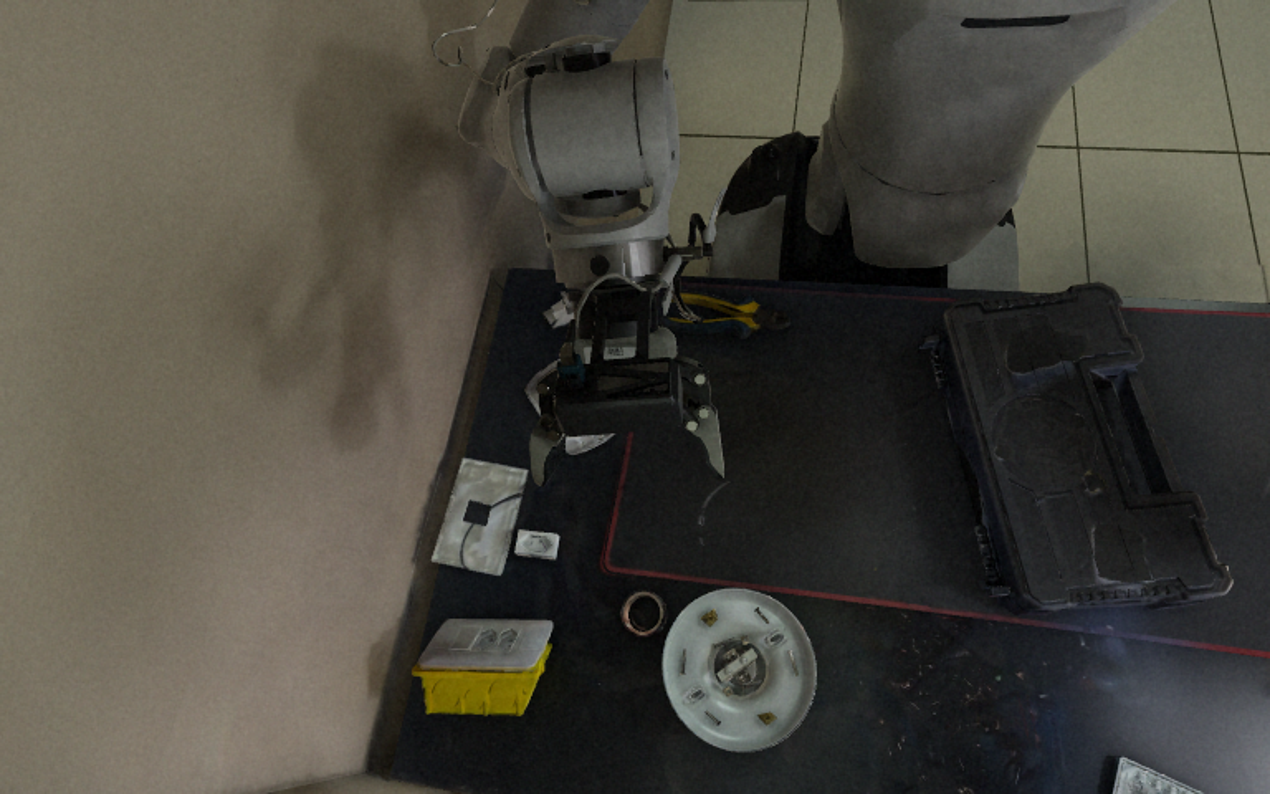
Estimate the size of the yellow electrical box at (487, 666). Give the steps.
Real size ≈ 12.1 cm
Opposite edges: (415, 665), (543, 668)
Apparent size = √((543 − 415)² + (668 − 665)²) = 128 px
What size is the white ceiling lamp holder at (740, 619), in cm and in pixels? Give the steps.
Real size ≈ 14.1 cm
Opposite edges: (684, 725), (794, 615)
Apparent size = √((794 − 684)² + (725 − 615)²) = 156 px
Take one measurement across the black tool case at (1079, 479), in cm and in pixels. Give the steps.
Real size ≈ 30.9 cm
Opposite edges: (1032, 296), (1112, 606)
Apparent size = √((1112 − 1032)² + (606 − 296)²) = 320 px
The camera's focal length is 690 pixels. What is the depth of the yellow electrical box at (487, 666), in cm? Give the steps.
Depth = focal length × real size / apparent size = 690 × 12.1 / 128 = 65.2 cm
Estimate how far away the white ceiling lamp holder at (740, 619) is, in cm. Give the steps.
Depth = focal length × real size / apparent size = 690 × 14.1 / 156 = 62.4 cm
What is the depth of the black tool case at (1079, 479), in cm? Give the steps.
Depth = focal length × real size / apparent size = 690 × 30.9 / 320 = 66.6 cm
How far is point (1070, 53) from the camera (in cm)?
52.9
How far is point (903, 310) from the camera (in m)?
0.795
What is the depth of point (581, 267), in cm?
43.1
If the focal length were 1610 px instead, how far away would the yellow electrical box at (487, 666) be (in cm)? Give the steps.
Depth = focal length × real size / apparent size = 1610 × 12.1 / 128 = 152.2 cm
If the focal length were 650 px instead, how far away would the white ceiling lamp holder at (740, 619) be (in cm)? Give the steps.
Depth = focal length × real size / apparent size = 650 × 14.1 / 156 = 58.8 cm
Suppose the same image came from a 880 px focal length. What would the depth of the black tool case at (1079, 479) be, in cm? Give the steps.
Depth = focal length × real size / apparent size = 880 × 30.9 / 320 = 85.0 cm
